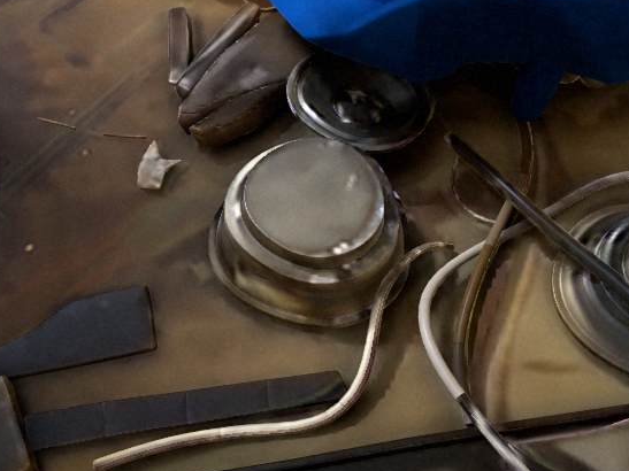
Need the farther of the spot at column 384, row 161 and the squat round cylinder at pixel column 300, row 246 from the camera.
The spot at column 384, row 161 sits farther back.

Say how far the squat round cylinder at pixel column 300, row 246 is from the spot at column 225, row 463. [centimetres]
Somewhere around 7.4cm.

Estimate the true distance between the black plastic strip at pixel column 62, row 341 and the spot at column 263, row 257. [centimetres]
~7.7cm

